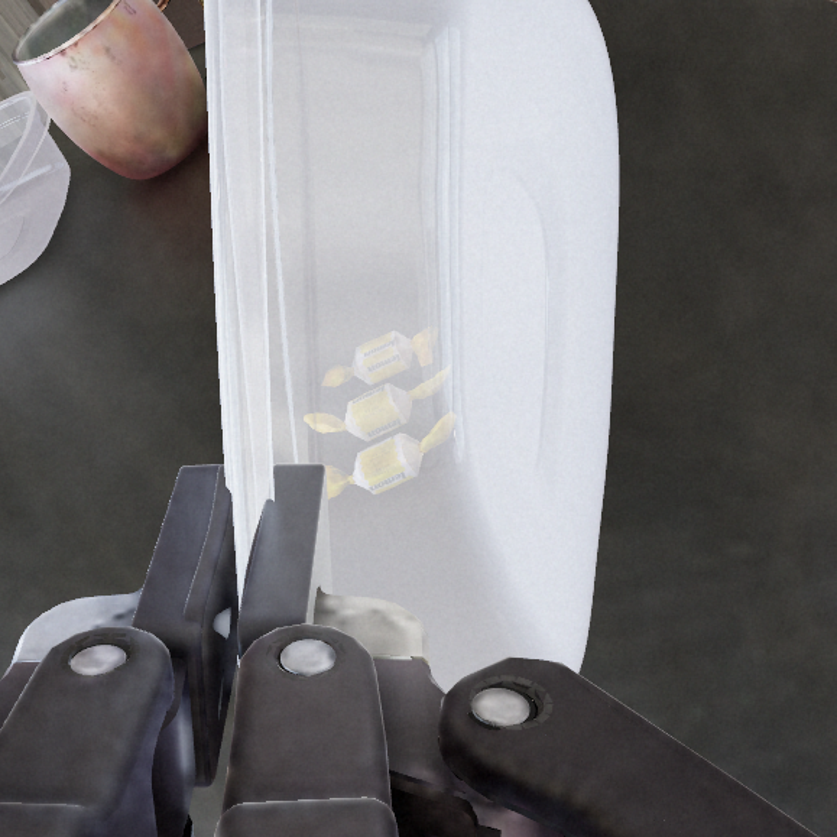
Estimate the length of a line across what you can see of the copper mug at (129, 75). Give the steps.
Real size ≈ 9.0 cm
Edges: (53, 121), (183, 43)
Apparent size = sqrt((183 - 53)^2 + (121 - 43)^2) = 152 px
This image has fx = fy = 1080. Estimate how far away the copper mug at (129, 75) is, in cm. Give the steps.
Depth = focal length * real size / apparent size = 1080 * 9.0 / 152 = 63.9 cm
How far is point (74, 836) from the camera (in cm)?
7.4
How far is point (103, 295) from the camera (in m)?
0.605
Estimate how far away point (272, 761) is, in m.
0.086
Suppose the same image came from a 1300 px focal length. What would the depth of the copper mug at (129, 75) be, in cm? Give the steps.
Depth = focal length * real size / apparent size = 1300 * 9.0 / 152 = 77.0 cm
